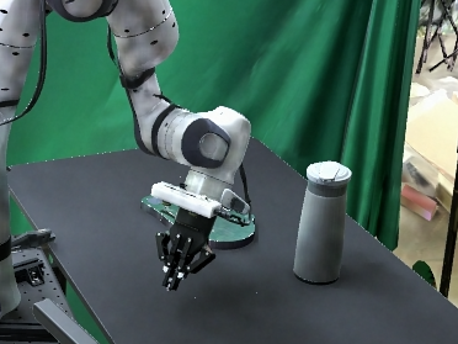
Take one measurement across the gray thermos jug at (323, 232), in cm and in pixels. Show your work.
Real span ≈ 9.0 cm
Edge pixels: (299, 230), (344, 235)
Span in pixels = √((344 - 299)² + (235 - 230)²) = 45 px
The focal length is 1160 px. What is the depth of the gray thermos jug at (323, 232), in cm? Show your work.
Depth = focal length · real span / span in pixels = 1160 · 9.0 / 45 = 232.0 cm
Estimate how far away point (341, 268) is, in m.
2.434
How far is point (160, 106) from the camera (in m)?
2.193
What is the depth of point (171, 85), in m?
2.957
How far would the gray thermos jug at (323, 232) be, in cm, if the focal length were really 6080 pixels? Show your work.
Depth = focal length · real span / span in pixels = 6080 · 9.0 / 45 = 1216.0 cm
